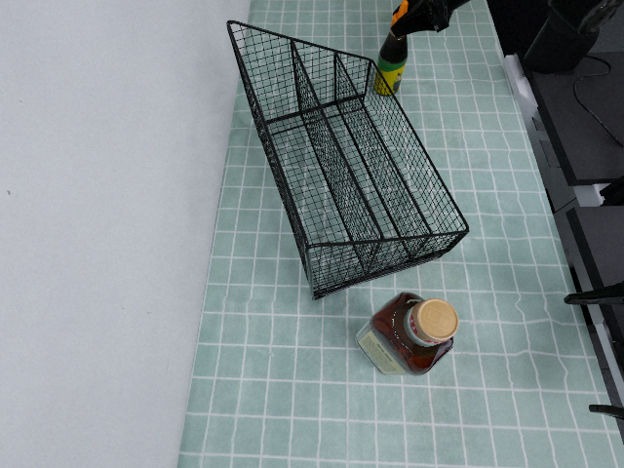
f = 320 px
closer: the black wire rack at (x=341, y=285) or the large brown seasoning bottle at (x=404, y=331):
The large brown seasoning bottle
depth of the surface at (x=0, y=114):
19 cm
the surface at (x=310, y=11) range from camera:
82 cm
